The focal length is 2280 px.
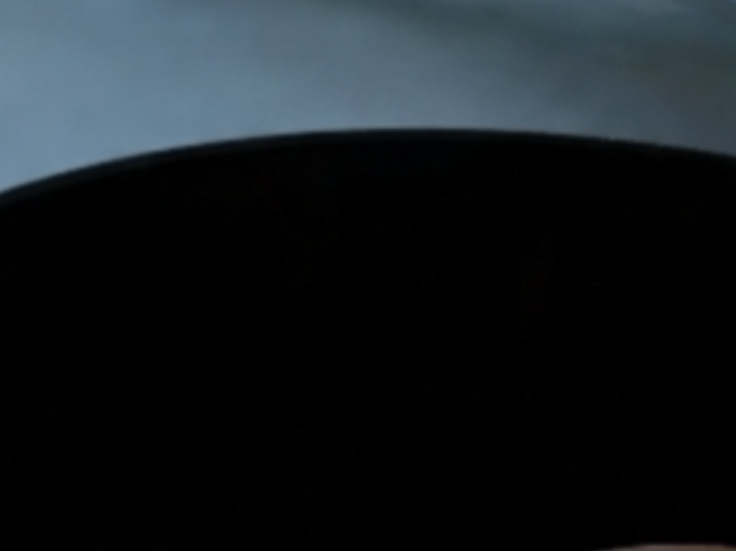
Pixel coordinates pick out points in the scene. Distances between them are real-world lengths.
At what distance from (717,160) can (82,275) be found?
8.2 cm

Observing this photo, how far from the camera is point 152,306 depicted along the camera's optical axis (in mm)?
271

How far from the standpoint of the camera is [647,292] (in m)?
0.292

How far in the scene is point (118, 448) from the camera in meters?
0.271

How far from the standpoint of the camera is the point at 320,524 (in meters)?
0.289

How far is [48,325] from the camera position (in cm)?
26.0

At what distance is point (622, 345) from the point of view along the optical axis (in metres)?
0.294

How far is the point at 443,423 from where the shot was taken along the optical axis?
0.294 meters

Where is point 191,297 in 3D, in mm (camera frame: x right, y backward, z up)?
(-21, -274, -3)

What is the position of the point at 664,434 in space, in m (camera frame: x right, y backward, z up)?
(0.039, -0.295, -0.021)

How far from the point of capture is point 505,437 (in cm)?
29.5

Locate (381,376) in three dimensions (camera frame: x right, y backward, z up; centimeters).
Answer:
(0.2, -29.0, -1.3)

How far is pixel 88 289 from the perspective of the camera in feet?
0.865
